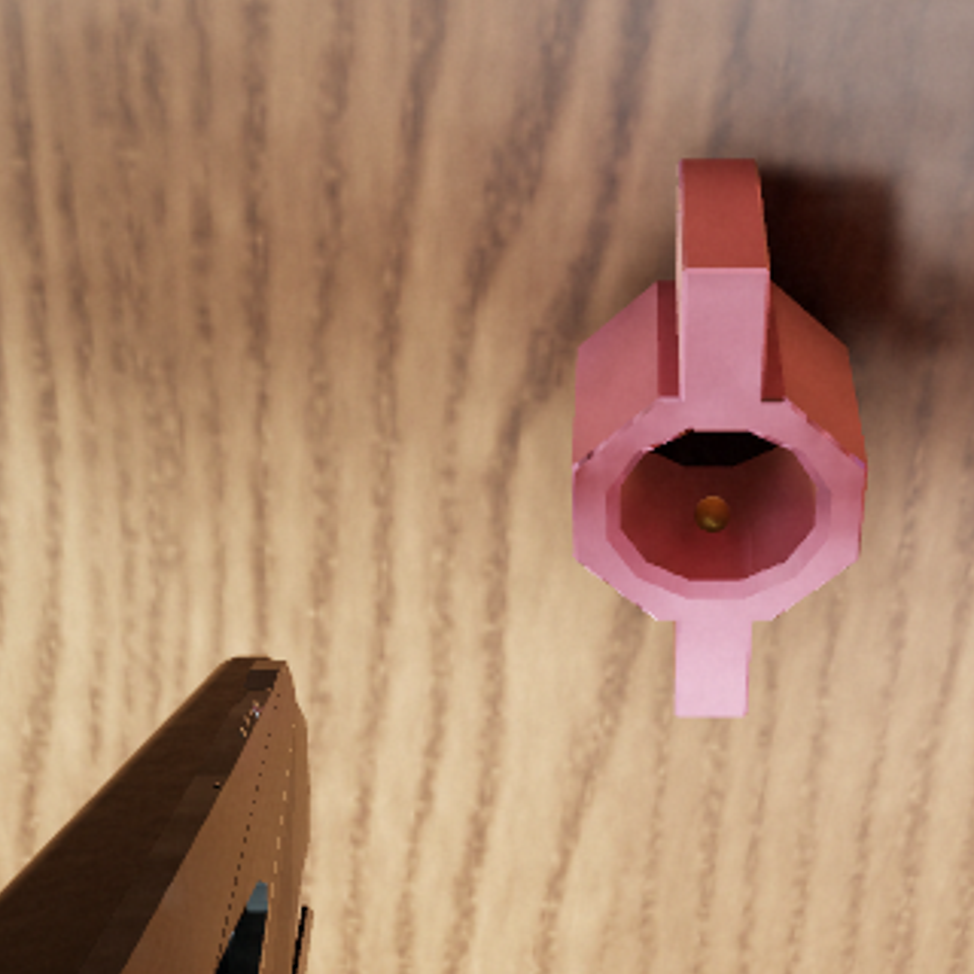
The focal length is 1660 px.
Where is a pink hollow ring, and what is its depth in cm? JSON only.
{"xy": [732, 573], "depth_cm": 13.1}
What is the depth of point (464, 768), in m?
0.165
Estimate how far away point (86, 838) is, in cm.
8.3
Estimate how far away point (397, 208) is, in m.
0.129
